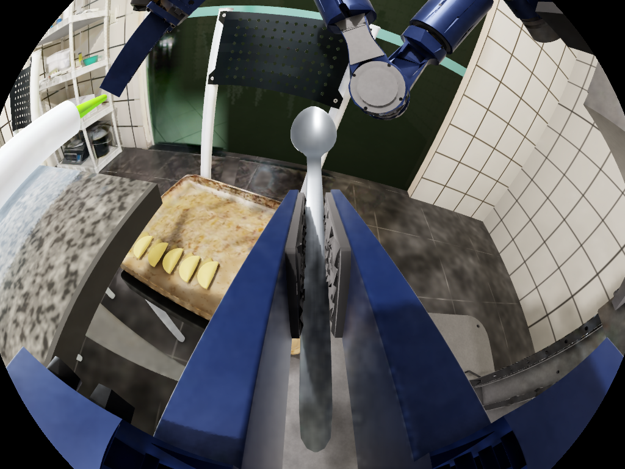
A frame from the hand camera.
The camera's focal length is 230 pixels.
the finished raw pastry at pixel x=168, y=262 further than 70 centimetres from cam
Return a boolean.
False

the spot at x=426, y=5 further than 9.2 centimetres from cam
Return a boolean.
True

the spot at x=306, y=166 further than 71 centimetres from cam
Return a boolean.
True

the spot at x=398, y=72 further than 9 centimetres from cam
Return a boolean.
True

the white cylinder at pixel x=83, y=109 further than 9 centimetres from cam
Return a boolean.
True

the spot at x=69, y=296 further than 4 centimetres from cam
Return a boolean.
True

